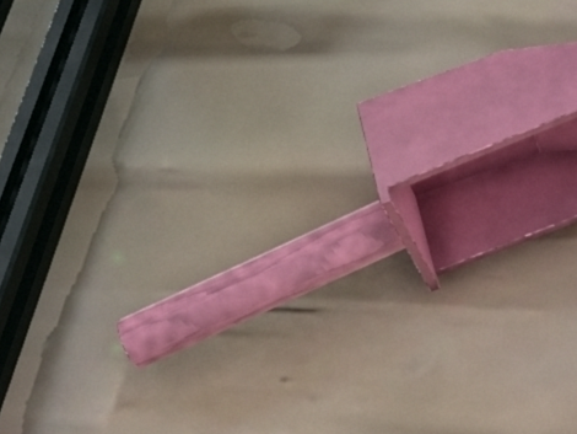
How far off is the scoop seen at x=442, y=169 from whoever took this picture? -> roughly 36.8 cm
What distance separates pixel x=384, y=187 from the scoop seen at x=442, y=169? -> roughly 1.5 cm
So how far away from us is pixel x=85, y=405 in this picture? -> roughly 42.7 cm
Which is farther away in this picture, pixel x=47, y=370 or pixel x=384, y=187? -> pixel x=47, y=370
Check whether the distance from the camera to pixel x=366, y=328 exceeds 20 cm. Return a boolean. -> true
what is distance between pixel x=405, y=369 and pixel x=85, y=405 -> roughly 9.8 cm
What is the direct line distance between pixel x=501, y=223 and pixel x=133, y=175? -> roughly 12.8 cm
